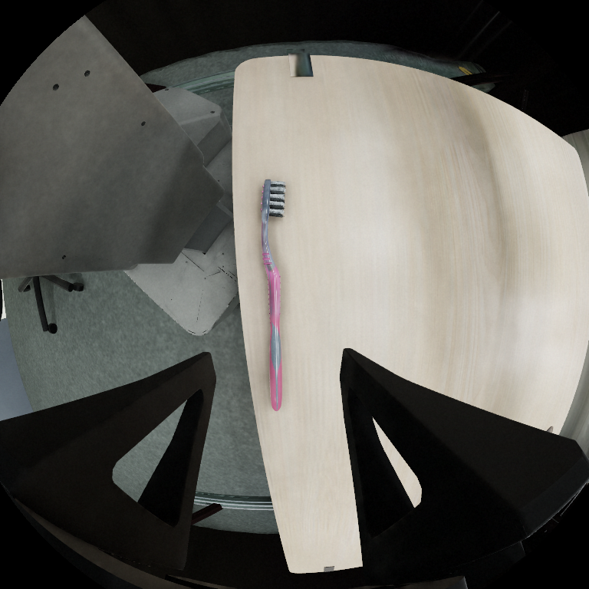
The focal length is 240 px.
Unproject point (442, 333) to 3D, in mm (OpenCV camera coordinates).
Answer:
(133, 35, 187)

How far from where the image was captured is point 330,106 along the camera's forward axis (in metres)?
0.163

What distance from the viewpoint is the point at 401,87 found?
6.26 inches

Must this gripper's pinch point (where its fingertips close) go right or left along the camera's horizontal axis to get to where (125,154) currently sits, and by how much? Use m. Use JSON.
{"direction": "left", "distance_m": 0.134}

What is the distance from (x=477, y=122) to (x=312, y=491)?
0.452 meters

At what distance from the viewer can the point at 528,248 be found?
7.00 inches

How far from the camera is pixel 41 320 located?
720 millimetres

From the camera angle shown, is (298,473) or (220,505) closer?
(298,473)

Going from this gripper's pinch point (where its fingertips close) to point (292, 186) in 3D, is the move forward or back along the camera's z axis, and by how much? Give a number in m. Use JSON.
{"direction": "forward", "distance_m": 0.086}

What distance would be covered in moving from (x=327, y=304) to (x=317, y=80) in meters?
0.205

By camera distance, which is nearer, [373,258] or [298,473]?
[373,258]

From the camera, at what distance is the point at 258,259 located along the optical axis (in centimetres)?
17.8

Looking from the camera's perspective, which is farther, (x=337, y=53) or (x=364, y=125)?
(x=337, y=53)

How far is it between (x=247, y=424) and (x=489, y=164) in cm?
105.2

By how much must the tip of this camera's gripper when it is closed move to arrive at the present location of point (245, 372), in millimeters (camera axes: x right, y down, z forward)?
(-173, 261, 762)

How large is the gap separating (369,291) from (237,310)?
0.692m

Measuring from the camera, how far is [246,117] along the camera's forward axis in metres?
0.164

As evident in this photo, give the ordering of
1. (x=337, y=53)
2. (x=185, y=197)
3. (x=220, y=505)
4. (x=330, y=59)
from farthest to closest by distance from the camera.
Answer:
(x=220, y=505) → (x=337, y=53) → (x=185, y=197) → (x=330, y=59)

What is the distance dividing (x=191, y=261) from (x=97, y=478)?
0.591 metres

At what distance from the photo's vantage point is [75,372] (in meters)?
0.855

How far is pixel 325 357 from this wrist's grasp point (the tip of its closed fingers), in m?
0.109

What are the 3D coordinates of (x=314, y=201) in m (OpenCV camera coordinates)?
(0.015, -0.071, 0.174)

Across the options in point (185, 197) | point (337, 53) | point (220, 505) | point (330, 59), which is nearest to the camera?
point (330, 59)

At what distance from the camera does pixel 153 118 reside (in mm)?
138

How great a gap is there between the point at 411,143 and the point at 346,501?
1.277 ft

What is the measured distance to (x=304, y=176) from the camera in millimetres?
171

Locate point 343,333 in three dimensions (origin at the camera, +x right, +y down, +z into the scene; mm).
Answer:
(39, 31, 185)
